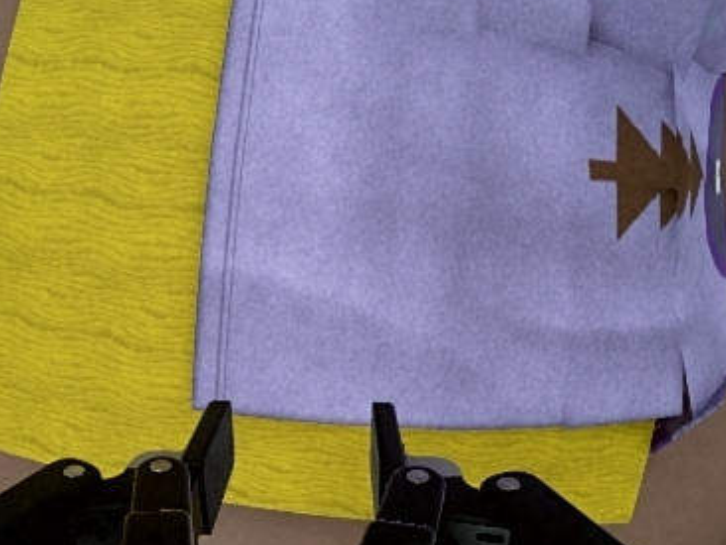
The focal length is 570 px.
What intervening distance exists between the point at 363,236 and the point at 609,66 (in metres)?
0.183

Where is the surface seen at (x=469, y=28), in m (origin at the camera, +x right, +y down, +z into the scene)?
(0.062, -0.140, 0.303)

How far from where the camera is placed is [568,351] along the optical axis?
0.319 meters

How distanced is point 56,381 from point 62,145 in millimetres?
142

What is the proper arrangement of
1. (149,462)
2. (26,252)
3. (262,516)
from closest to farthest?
(149,462), (26,252), (262,516)

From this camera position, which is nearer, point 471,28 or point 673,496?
point 471,28

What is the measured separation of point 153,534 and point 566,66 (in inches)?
12.67

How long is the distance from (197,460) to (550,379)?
247 mm

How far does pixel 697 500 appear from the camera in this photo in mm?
415

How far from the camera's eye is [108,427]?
1.015 ft

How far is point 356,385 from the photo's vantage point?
31.2 cm

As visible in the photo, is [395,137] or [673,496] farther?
[673,496]

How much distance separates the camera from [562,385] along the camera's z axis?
1.047 feet

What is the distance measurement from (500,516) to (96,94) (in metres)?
0.310

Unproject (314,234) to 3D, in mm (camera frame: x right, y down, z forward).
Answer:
(-26, -20, 307)

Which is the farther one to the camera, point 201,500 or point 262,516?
point 262,516

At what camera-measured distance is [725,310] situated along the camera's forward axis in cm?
38.1

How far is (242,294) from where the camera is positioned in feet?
1.004

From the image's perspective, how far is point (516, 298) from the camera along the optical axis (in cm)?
31.5

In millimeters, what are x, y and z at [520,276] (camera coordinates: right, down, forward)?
(89, 3, 315)

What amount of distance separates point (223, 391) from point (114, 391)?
0.068m

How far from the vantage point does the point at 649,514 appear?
1.352 feet

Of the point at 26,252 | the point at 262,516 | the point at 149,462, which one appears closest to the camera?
the point at 149,462
